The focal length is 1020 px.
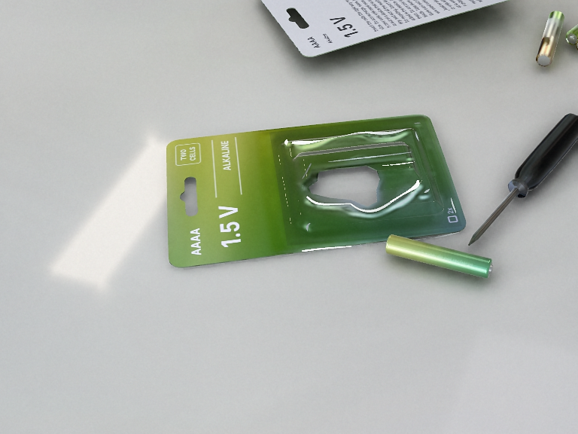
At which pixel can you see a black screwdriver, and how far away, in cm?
[551,145], 43.1 cm

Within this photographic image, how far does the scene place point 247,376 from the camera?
0.360 meters

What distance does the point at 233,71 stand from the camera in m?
0.504

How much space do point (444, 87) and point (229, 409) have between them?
0.208 meters

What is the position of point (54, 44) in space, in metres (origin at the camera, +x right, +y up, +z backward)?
(-0.122, 0.089, -0.530)

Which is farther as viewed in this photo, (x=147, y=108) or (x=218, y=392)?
(x=147, y=108)

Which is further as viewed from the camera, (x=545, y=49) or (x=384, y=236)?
(x=545, y=49)

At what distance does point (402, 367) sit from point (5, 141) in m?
0.221

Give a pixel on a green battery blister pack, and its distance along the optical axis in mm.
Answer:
(236, 200), 428 mm

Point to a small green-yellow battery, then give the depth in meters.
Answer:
(394, 248), 0.396 meters

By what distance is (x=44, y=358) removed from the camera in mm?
371

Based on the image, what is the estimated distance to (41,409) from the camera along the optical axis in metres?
0.354

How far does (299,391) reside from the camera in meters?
0.354

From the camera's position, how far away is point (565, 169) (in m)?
0.435

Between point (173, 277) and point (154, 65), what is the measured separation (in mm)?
152

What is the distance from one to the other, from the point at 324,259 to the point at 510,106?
5.12 inches

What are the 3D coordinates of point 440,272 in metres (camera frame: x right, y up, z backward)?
(0.058, -0.021, -0.394)

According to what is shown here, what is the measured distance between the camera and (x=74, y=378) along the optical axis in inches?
14.32

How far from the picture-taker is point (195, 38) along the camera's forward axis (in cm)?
52.8

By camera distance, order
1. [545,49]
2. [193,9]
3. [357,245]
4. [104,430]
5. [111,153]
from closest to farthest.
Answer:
[104,430] < [357,245] < [111,153] < [545,49] < [193,9]
